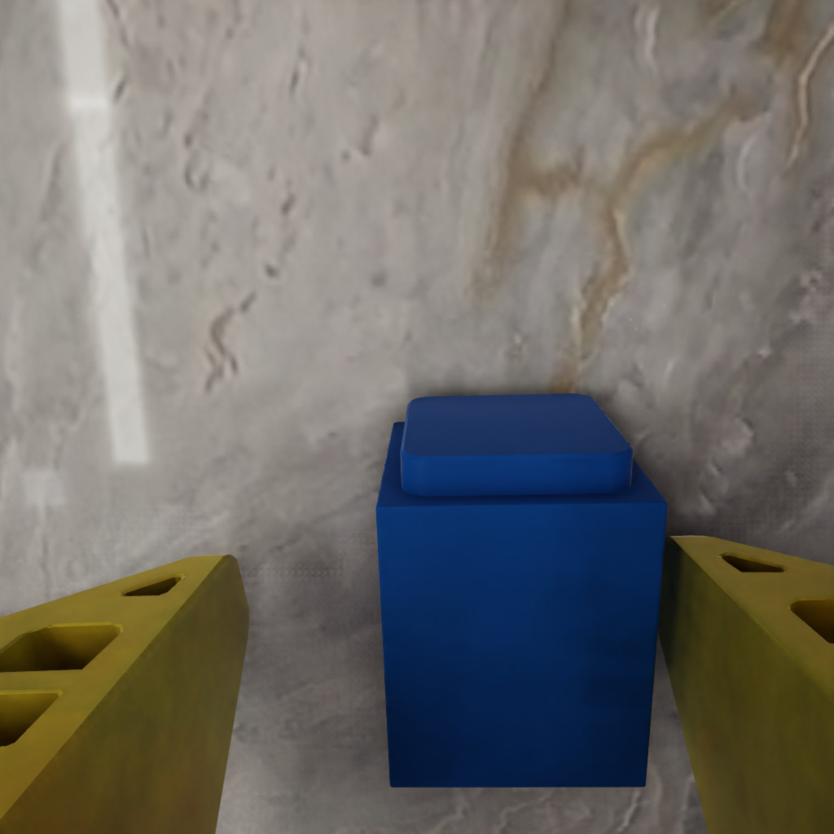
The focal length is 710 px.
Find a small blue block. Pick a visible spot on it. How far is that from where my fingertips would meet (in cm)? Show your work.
Where the fingertips would meet: at (448, 576), depth ≈ 9.8 cm
Small blue block: at (520, 633), depth ≈ 8.1 cm
Ahead = object depth - fingertip depth = 8.1 - 9.8 = -1.7 cm
Right of the fingertips ≈ 0.7 cm
Down from the fingertips ≈ 0.3 cm
Total distance = √(ahead² + right² + down²) = √((-1.7)² + 0.7² + 0.3²) = 1.9 cm
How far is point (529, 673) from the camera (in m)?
0.083
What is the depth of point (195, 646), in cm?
8.0
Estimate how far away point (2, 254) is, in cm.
10.2
